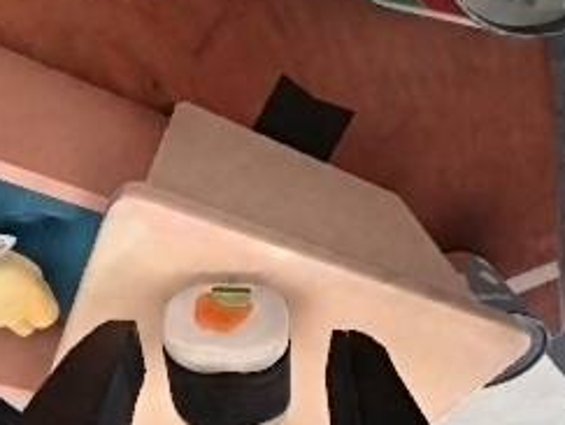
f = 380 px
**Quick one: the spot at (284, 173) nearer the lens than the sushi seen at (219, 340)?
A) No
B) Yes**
A)

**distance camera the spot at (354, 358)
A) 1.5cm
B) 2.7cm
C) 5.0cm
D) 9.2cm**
D)

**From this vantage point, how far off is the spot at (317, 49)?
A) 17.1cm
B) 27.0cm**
A)

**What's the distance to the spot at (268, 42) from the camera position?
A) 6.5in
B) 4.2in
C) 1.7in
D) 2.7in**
A)

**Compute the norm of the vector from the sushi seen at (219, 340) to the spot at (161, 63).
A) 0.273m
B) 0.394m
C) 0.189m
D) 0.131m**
D)

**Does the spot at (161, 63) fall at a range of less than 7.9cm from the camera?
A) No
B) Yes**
A)

